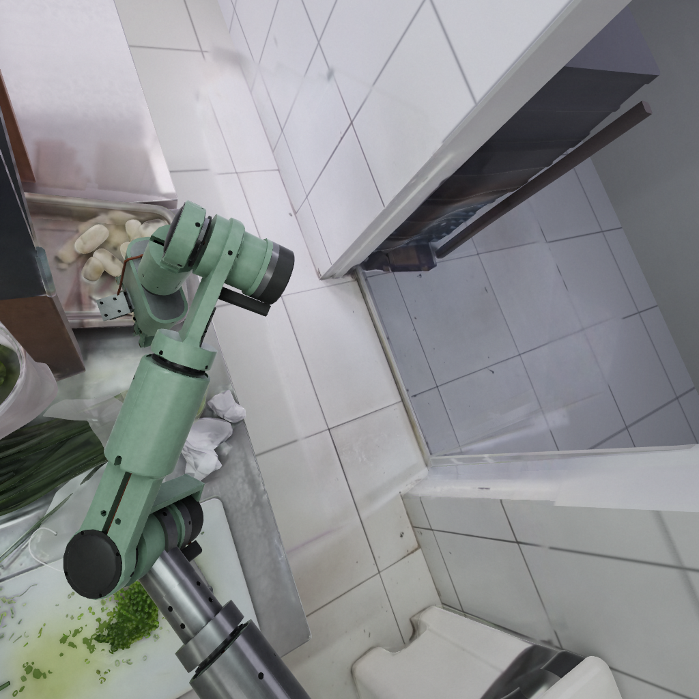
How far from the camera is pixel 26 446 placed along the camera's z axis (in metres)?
0.619

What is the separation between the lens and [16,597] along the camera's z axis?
2.013ft

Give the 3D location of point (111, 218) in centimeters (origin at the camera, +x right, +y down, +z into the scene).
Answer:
(-40.7, -22.5, 76.2)

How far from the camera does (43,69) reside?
783mm

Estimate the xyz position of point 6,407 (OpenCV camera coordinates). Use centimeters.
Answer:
(-42.2, 7.2, 54.7)

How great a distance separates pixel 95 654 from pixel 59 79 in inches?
36.98

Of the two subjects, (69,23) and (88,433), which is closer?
(88,433)

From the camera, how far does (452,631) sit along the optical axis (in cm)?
156.8

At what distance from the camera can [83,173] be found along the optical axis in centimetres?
76.4

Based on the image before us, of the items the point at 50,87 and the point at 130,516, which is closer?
the point at 130,516

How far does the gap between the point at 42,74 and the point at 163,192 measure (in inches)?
10.95

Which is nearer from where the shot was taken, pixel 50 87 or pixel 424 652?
pixel 50 87

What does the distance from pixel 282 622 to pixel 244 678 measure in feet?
1.262

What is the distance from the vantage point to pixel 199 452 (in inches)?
27.95

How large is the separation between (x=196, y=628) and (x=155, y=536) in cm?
9.5

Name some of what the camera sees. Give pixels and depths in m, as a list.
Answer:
- crumpled white paper [218,430]: 0.766 m

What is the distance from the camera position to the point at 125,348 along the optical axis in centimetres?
76.3

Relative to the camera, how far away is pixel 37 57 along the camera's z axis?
78.4 centimetres
